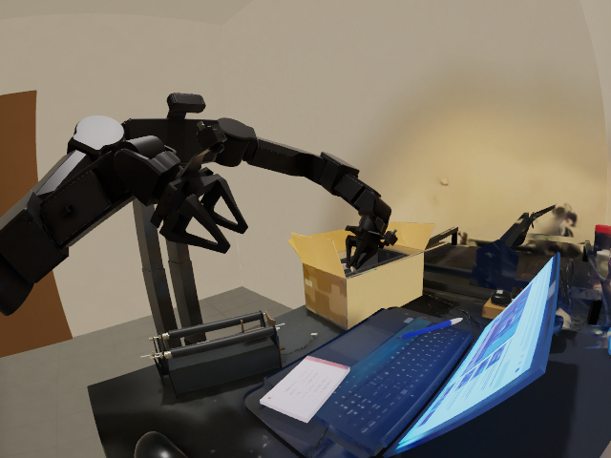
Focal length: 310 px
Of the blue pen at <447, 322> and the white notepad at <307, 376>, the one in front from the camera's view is the white notepad.
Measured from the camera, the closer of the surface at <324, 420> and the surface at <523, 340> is the surface at <523, 340>.
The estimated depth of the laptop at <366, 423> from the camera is 352mm.
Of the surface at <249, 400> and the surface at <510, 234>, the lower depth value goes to the surface at <249, 400>.
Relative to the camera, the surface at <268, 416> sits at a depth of 398mm.
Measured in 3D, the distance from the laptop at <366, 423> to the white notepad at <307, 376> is 135mm.
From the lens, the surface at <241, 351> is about 516mm away.
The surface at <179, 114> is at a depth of 684mm.
